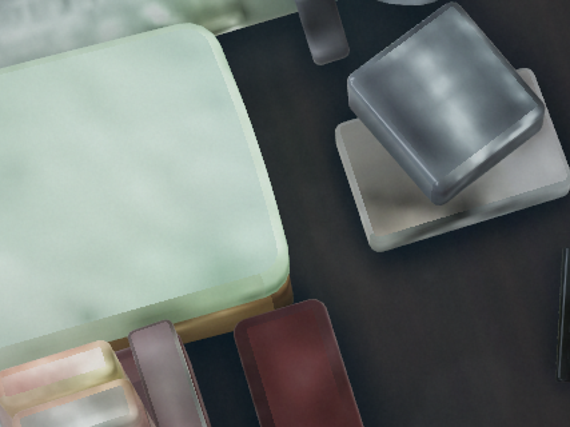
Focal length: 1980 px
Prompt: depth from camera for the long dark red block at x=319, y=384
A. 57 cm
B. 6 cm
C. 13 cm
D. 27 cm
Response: A

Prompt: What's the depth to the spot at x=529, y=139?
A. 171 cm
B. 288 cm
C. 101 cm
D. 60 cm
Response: D

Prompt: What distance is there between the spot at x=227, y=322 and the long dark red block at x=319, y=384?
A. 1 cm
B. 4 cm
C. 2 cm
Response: B

